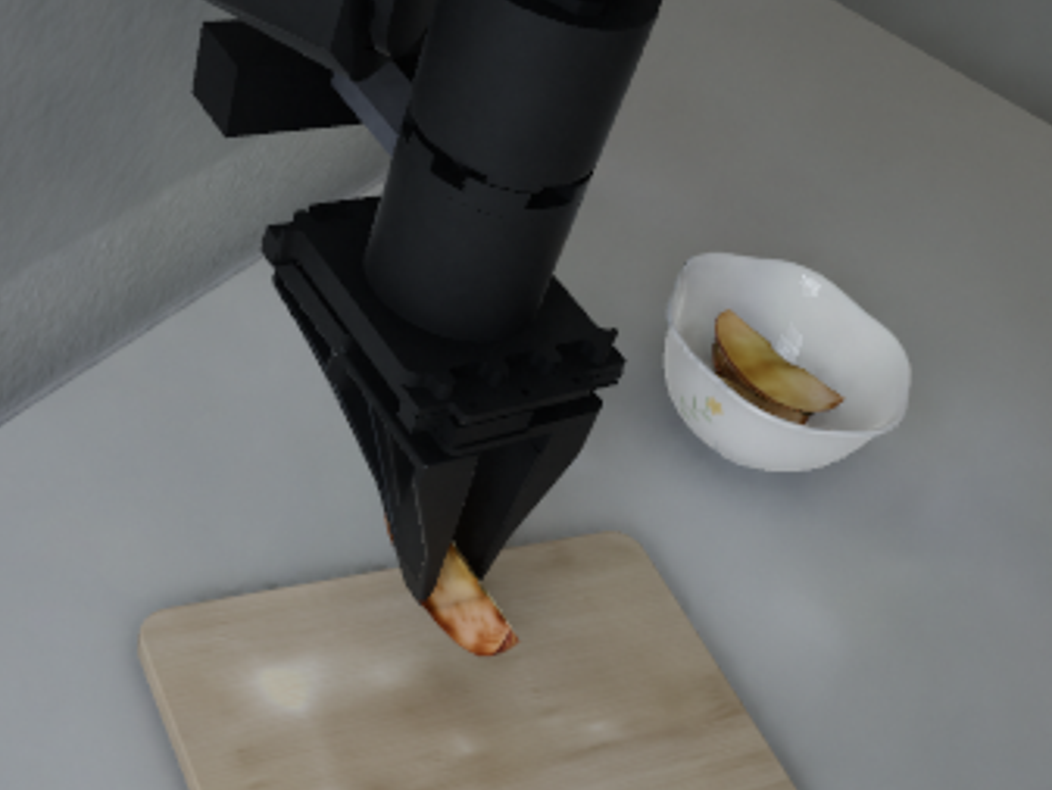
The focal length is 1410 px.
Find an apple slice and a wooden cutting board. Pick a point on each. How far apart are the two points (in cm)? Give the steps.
Apple slice: pixel (810, 398), depth: about 65.4 cm
Wooden cutting board: pixel (357, 741), depth: about 49.6 cm
Offset across the image: about 24.7 cm
Depth offset = 65.4 - 49.6 = 15.8 cm
Distance = sqrt(offset across the image^2 + depth offset^2) = sqrt(24.7^2 + 15.8^2) = 29.3 cm
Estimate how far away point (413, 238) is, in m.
0.404
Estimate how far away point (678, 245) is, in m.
0.775
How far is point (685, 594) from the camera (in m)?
0.603
